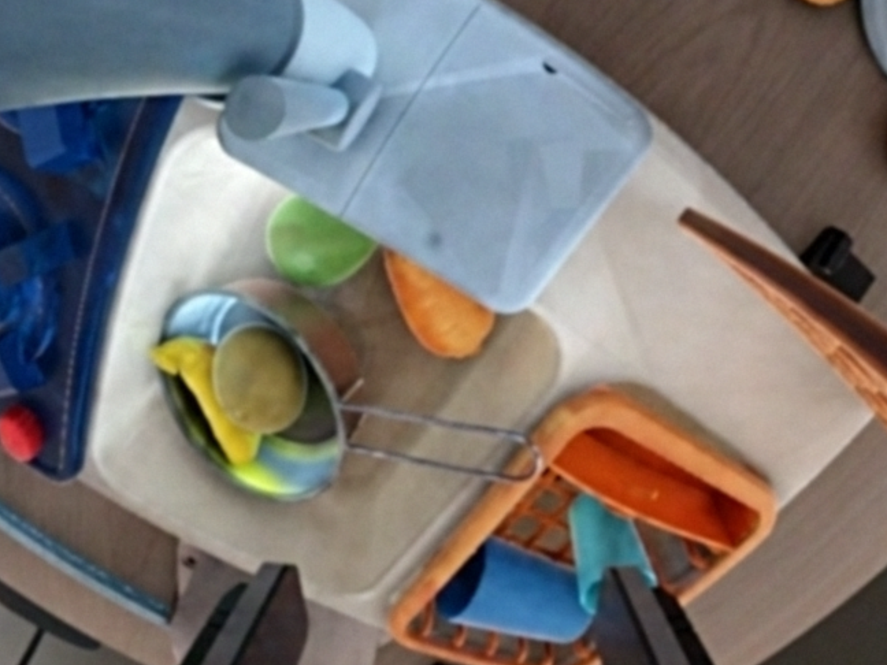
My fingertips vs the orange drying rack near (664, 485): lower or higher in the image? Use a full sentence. In the image, the fingertips appear lower than the orange drying rack near (664, 485).
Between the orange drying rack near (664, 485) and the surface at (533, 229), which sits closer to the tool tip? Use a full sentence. When the orange drying rack near (664, 485) and the surface at (533, 229) are compared by distance to the fingertips, the closer is the surface at (533, 229).
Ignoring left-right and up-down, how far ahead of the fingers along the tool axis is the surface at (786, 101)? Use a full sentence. Counting only the direction the gripper points, the surface at (786, 101) is ahead of the jaw tips by 0.145 metres.
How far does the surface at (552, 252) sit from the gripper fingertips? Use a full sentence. Measured at the fingertips, my distance to the surface at (552, 252) is 0.086 metres.
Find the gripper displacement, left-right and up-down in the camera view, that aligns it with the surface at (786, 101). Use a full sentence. Lining up the fingers on the surface at (786, 101) means moving them 0.169 metres to the right and 0.163 metres up.
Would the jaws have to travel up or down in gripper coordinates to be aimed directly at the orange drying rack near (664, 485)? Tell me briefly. The gripper should go down.
